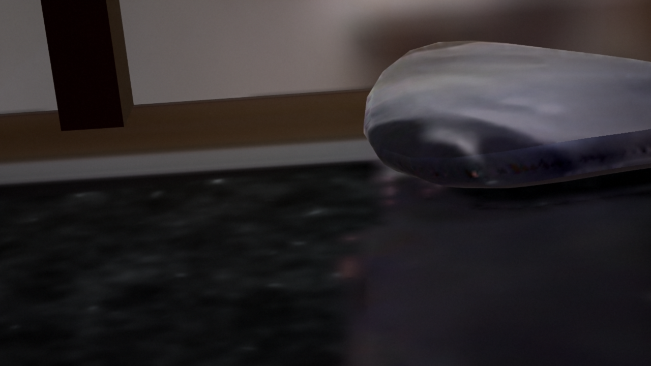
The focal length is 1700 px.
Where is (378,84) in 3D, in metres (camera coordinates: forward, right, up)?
(1.074, 0.033, 0.063)

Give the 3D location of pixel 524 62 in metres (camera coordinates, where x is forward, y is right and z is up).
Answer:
(1.058, 0.124, 0.075)

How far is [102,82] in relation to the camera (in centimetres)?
115.6

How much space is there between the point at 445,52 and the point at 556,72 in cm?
9.1

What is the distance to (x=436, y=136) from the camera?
970 mm

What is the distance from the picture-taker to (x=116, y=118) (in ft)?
3.824

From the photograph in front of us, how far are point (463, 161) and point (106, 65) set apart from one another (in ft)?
1.000

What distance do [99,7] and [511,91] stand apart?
11.72 inches

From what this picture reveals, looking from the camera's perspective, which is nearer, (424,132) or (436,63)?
(424,132)

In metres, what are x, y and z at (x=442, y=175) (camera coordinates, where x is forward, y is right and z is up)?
(0.964, 0.067, 0.004)

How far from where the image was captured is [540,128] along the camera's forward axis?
970mm

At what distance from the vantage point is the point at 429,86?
3.398 ft

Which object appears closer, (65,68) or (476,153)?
(476,153)

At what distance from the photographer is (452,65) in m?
1.066

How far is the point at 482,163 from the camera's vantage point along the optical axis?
3.147ft

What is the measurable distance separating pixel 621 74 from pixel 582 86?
0.031 meters

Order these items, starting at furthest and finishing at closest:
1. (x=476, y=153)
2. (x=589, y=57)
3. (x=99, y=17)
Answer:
1. (x=99, y=17)
2. (x=589, y=57)
3. (x=476, y=153)

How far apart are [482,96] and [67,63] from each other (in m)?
0.307

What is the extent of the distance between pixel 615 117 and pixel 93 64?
0.371m

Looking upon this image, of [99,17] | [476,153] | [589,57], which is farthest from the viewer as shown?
[99,17]

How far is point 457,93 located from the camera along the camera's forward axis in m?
1.016

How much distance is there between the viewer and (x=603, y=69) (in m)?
1.033
